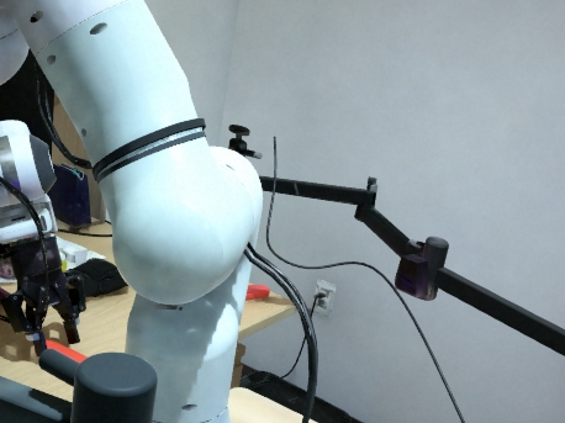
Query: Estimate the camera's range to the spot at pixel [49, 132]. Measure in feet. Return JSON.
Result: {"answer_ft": 2.6}
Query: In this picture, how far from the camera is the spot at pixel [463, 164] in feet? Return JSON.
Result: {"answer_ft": 6.7}
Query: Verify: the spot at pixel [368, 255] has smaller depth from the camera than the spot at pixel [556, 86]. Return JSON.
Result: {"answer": false}
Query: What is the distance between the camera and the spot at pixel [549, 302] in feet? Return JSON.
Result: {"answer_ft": 6.5}
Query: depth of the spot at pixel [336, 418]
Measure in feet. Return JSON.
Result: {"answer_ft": 7.0}
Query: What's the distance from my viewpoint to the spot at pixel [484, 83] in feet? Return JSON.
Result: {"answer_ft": 6.5}
